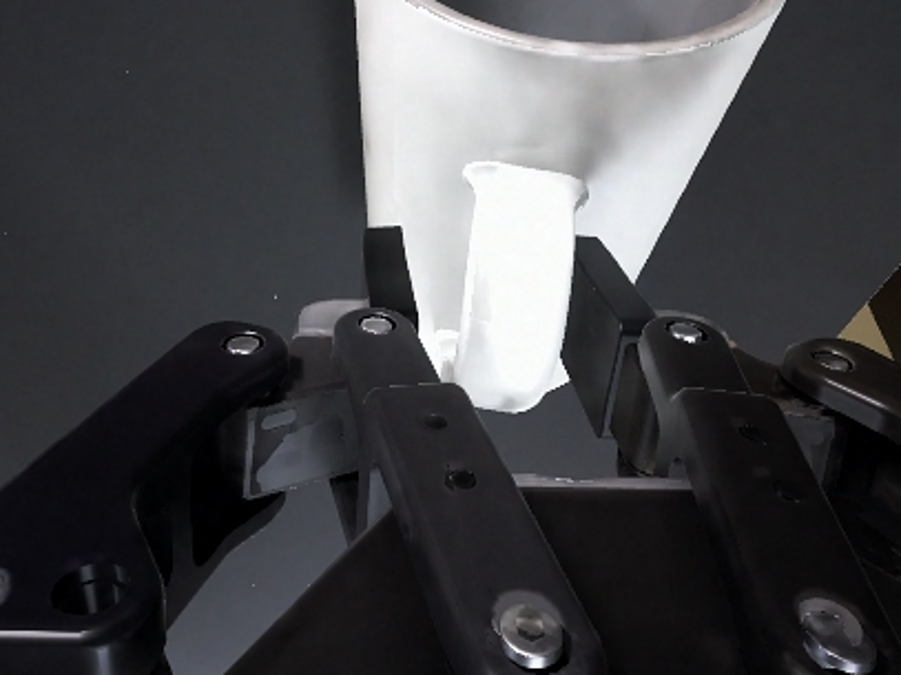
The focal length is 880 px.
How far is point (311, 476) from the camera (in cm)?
12.4
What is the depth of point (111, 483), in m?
0.09
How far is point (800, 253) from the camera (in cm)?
29.9
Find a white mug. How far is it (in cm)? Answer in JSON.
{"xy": [510, 105], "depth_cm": 15.3}
